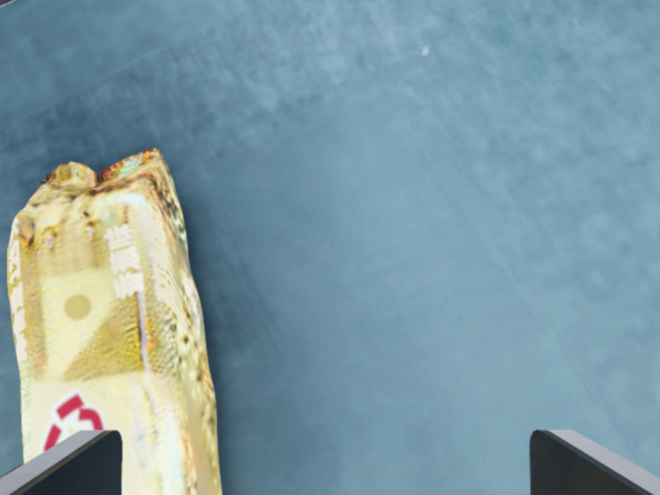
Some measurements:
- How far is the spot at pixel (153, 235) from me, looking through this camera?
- 6.2 inches or so.
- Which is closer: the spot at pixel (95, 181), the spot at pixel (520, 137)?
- The spot at pixel (95, 181) is closer to the camera.
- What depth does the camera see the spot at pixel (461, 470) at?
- I'd estimate 7.2 inches.
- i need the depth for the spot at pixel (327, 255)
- 8.0 inches or so.
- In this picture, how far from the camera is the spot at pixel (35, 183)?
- The spot at pixel (35, 183) sits about 8.3 inches away.
